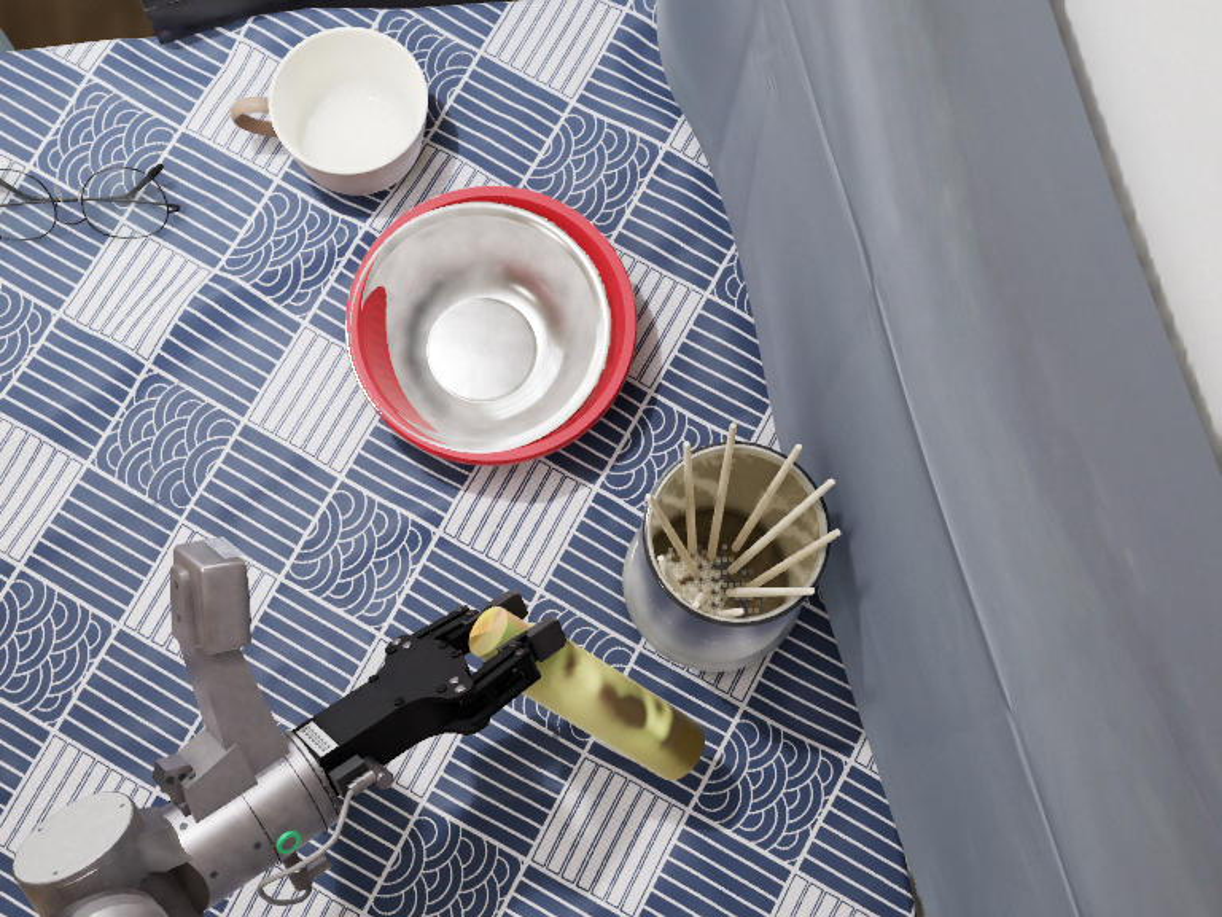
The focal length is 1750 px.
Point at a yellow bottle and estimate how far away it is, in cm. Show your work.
Pixel: (565, 685)
Edges: (599, 740), (635, 681)
Size in pixels = sqrt((635 - 599)^2 + (740 - 681)^2) = 69 px
Actual size: about 4.0 cm
Distance = focal length * actual size / size in pixels = 1750 * 4.0 / 69 = 101.4 cm
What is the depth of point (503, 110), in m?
1.22
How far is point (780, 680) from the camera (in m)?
1.13
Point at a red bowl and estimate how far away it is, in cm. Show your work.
Pixel: (366, 343)
Edges: (346, 326), (638, 326)
Size in pixels = 638 - 346 = 292 px
Actual size: about 18.7 cm
Distance = focal length * actual size / size in pixels = 1750 * 18.7 / 292 = 112.1 cm
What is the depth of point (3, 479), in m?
1.15
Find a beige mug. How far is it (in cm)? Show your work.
Pixel: (326, 89)
Edges: (283, 60), (418, 154)
Size in pixels = sqrt((418 - 283)^2 + (154 - 60)^2) = 165 px
Actual size: about 10.7 cm
Distance = focal length * actual size / size in pixels = 1750 * 10.7 / 165 = 113.5 cm
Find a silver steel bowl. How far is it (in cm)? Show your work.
Pixel: (514, 330)
Edges: (451, 204), (521, 447)
Size in pixels = sqrt((521 - 451)^2 + (447 - 204)^2) = 253 px
Actual size: about 17.0 cm
Distance = focal length * actual size / size in pixels = 1750 * 17.0 / 253 = 117.6 cm
